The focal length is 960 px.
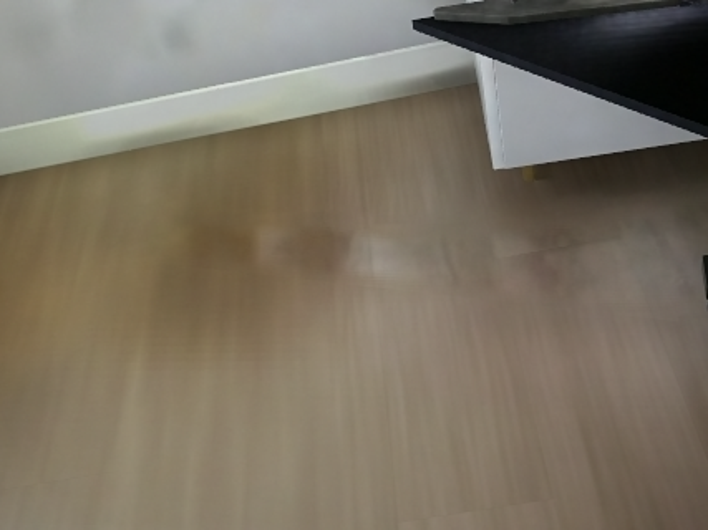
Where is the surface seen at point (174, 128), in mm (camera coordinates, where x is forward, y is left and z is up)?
(2215, 412, 314)

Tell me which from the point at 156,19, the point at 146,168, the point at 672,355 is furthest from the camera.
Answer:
the point at 146,168

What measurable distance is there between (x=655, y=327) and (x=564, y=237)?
266mm

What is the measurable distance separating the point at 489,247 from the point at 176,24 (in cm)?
83.3

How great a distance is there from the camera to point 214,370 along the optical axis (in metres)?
1.704

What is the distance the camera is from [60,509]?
155.3 centimetres

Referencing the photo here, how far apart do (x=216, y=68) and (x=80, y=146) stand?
0.383 meters

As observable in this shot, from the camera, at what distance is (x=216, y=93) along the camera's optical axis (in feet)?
7.076

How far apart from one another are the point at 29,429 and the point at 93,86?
2.696ft

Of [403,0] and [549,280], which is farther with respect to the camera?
[403,0]

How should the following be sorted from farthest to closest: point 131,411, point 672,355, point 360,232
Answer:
point 360,232 > point 131,411 > point 672,355

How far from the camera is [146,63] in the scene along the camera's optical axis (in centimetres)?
210.9

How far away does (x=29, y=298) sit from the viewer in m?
1.942

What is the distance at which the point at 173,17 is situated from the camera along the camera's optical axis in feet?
6.681

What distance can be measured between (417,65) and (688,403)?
39.63 inches

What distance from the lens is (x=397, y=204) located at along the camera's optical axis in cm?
192.9

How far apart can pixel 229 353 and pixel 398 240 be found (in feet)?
1.284

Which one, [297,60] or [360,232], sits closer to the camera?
[360,232]

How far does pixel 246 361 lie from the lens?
1.703 m

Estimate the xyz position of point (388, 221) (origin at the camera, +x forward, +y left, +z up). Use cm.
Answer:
(189.8, -6.9, 8.7)

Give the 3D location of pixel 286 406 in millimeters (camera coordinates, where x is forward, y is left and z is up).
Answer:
(1613, 114, -237)

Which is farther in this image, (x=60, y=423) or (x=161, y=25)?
(x=161, y=25)

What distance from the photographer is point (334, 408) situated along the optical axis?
1.591m
